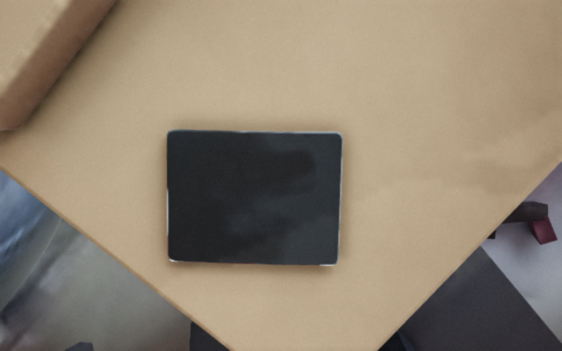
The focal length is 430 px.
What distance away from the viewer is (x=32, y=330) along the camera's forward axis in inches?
45.07

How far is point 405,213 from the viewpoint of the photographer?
18.4 centimetres

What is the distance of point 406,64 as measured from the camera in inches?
6.88

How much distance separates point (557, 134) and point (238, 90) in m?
0.132

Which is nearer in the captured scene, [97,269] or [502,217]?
[502,217]

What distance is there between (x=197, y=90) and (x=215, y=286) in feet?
0.278

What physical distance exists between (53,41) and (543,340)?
1023 mm

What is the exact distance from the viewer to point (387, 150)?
18.0cm

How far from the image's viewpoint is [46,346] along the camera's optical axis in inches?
45.33

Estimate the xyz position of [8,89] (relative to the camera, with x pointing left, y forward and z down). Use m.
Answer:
(0.095, 0.151, -0.030)

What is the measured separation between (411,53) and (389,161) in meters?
0.045

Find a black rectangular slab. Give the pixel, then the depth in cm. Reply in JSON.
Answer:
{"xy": [228, 221], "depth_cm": 18.0}

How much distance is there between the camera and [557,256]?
1.100 m

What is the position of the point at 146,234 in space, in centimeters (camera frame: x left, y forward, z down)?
(5.8, 18.7, 2.6)

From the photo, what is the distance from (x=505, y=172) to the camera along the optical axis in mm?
181

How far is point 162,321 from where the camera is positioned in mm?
1137

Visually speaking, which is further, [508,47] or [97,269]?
[97,269]
